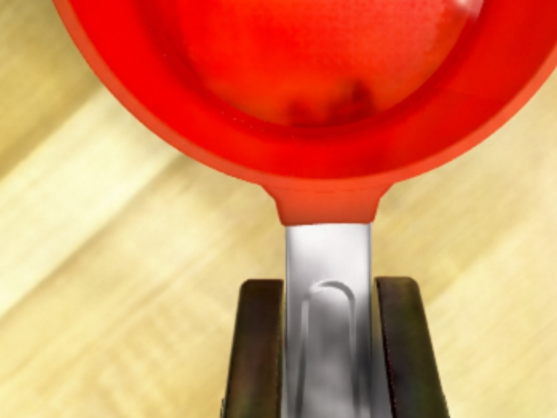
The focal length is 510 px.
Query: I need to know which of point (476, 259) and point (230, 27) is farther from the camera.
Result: point (476, 259)
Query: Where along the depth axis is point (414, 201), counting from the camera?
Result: 14.2 centimetres
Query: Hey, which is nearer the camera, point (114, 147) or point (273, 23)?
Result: point (273, 23)
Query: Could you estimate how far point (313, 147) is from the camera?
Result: 9.3 centimetres
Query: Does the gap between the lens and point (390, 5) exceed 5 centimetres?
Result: yes
